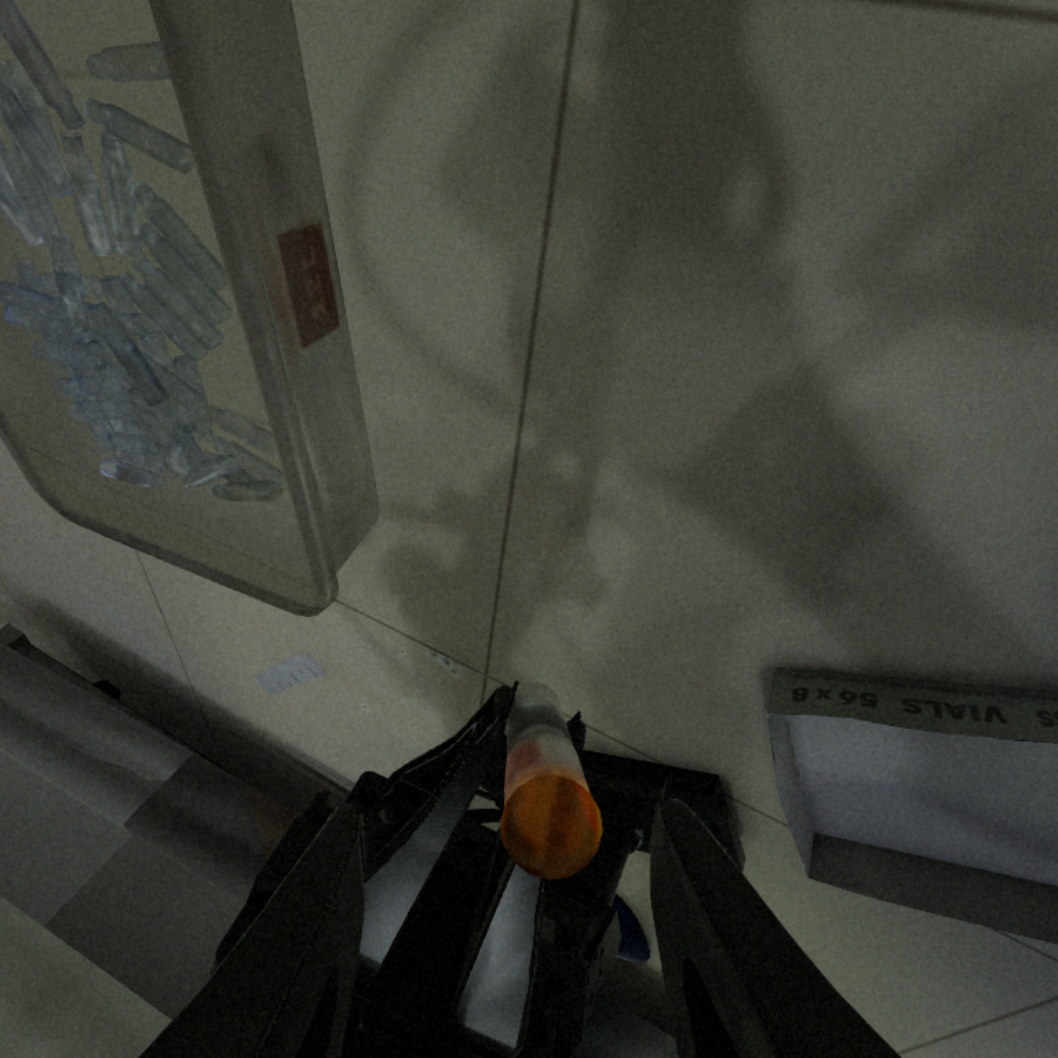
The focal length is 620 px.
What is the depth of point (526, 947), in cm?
15.0
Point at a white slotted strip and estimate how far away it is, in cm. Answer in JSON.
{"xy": [283, 674], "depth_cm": 64.7}
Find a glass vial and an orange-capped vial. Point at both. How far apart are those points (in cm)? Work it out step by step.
Glass vial: at (163, 434), depth ~ 41.5 cm
Orange-capped vial: at (558, 809), depth ~ 9.7 cm
Offset in the image plane ~ 25.8 cm
Depth offset = 41.5 - 9.7 = 31.8 cm
Distance = sqrt(offset in the image plane**2 + depth offset**2) = sqrt(25.8**2 + 31.8**2) = 40.9 cm
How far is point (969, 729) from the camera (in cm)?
27.1
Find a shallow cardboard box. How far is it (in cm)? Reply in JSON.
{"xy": [938, 821], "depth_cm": 34.5}
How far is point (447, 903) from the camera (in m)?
0.192
